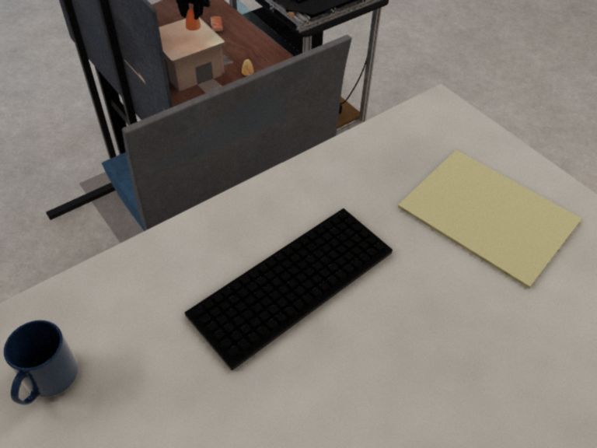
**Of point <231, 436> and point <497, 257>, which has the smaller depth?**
Point <231, 436>.

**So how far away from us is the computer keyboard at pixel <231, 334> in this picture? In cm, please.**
It's 95.1 cm away.

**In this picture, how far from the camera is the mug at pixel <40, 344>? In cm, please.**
It's 91.5 cm away.

